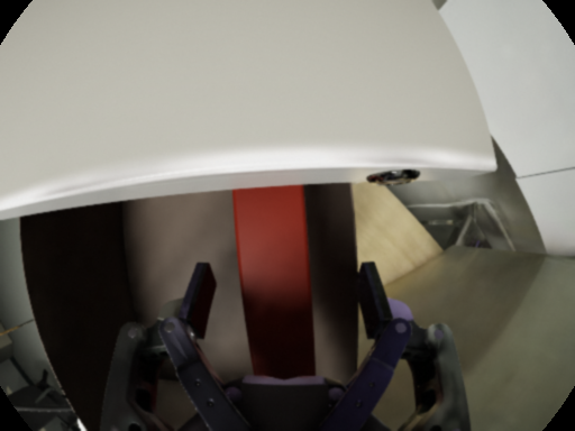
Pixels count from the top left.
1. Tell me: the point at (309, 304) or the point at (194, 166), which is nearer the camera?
point at (194, 166)
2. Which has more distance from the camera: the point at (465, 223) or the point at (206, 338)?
point at (465, 223)
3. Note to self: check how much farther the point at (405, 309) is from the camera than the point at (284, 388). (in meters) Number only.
0.03
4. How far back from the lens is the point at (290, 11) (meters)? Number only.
0.06
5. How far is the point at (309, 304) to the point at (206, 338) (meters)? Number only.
0.32
